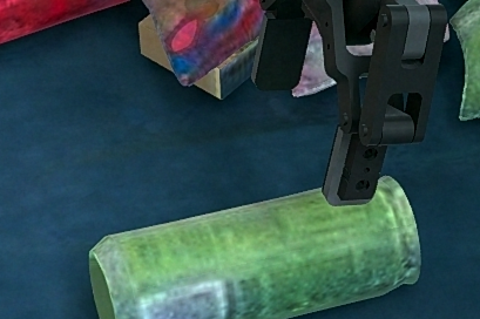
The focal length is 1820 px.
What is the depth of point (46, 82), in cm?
101.9
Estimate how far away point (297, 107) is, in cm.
99.2
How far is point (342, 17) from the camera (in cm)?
74.2
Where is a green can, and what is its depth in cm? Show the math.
Position in the image: (316, 269)
Edges: (95, 302), (417, 230)
Size in the image = √((417 − 95)² + (302 − 230)²) = 330 px
Actual size ≈ 15.4 cm
Depth = focal length × actual size ÷ size in the image = 1820 × 15.4 ÷ 330 = 84.9 cm
